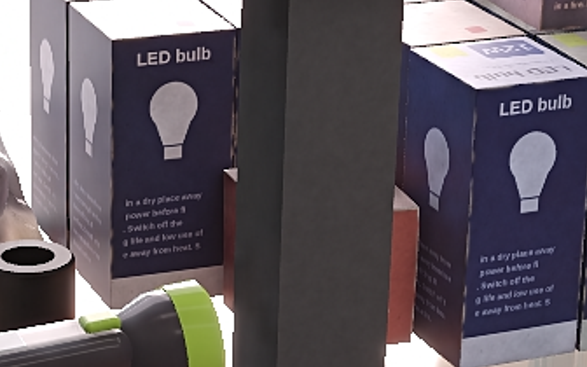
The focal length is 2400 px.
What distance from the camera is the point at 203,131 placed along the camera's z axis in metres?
1.35

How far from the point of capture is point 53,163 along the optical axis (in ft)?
4.71

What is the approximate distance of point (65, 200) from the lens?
4.657 ft

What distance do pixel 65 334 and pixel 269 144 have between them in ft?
1.37

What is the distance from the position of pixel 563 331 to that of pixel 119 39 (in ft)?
0.96

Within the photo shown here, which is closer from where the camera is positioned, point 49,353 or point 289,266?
point 289,266

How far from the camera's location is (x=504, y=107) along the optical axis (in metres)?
1.25

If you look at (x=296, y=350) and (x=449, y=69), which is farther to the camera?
(x=449, y=69)

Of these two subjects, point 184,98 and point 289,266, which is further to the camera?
point 184,98

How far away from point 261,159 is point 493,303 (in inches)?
19.16

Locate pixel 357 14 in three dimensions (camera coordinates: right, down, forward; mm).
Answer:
(21, -56, 800)

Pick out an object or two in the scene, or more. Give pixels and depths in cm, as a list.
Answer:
- flashlight (149, 346): 121.0 cm

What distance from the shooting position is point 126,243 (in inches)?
53.22

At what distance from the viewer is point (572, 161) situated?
4.213ft

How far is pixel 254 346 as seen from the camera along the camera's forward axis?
852 millimetres

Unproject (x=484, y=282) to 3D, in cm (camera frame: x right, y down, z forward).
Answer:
(10.3, 5.3, 128.6)

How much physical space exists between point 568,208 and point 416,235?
0.08 meters

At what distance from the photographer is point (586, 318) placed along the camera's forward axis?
1.32 m
